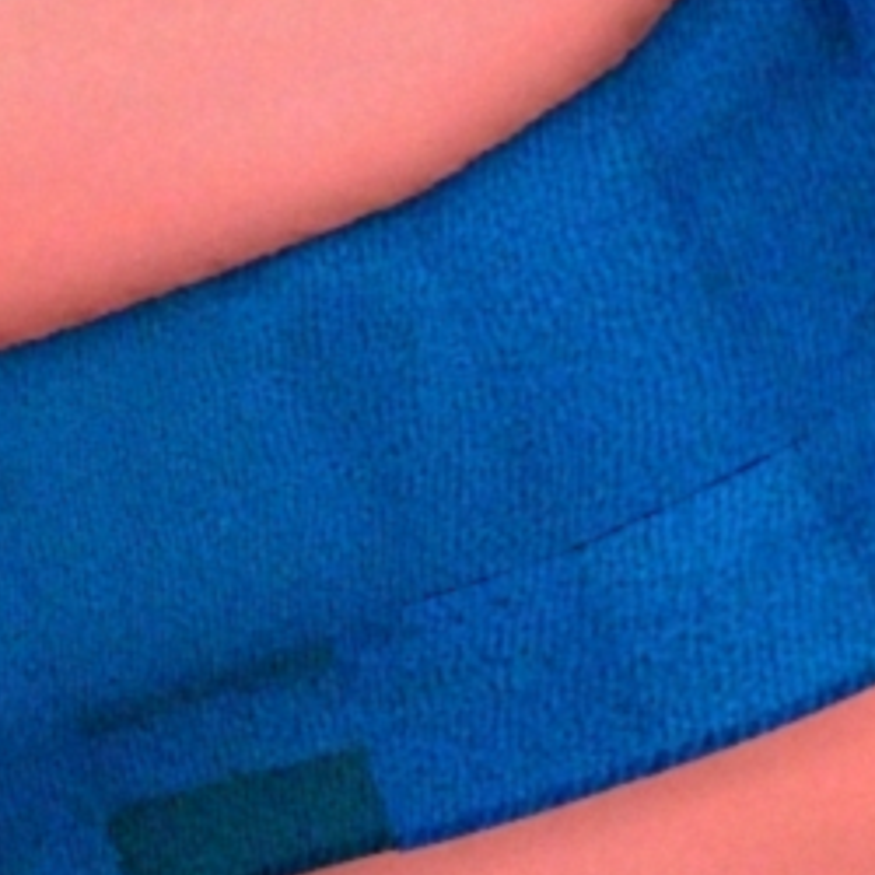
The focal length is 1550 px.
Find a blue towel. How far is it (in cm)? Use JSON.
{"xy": [624, 362], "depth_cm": 28.2}
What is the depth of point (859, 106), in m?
0.237
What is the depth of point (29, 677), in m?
0.299
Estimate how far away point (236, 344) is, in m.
0.306
